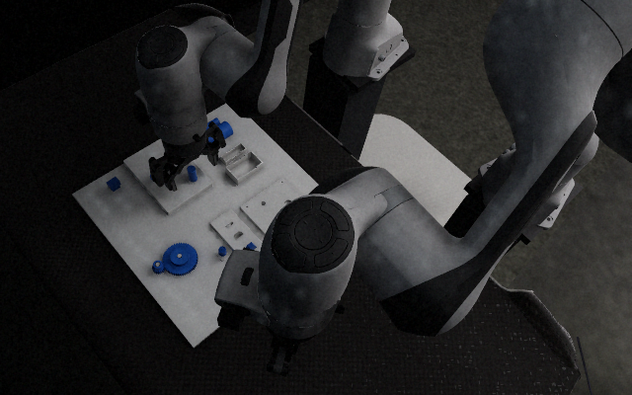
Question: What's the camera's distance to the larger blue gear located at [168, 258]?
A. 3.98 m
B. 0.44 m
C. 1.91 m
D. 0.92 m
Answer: D

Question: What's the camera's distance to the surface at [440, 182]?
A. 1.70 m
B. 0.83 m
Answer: A

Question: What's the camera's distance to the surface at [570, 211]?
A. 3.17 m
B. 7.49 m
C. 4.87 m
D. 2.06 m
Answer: D

